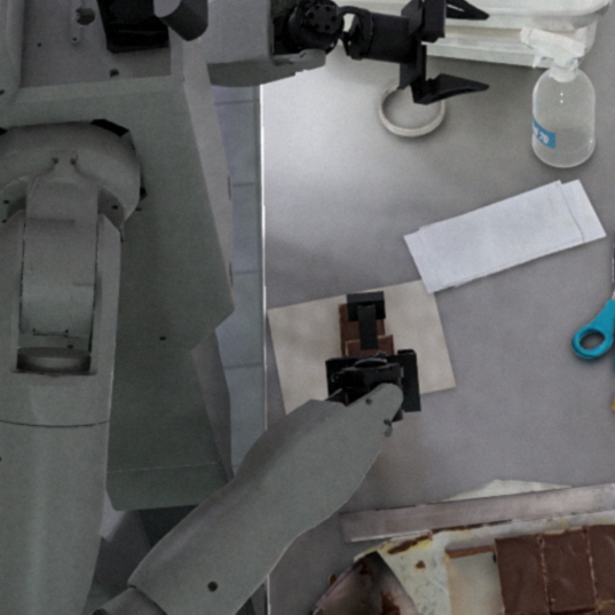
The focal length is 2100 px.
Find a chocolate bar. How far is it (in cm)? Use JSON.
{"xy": [564, 597], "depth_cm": 232.7}
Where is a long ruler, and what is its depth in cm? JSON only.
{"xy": [394, 522], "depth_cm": 241.4}
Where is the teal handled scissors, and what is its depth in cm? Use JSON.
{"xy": [605, 322], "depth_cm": 254.9}
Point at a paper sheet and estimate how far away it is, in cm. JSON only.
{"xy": [590, 228], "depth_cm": 263.9}
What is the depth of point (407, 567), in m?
2.38
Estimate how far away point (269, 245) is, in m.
2.65
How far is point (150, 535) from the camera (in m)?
2.83
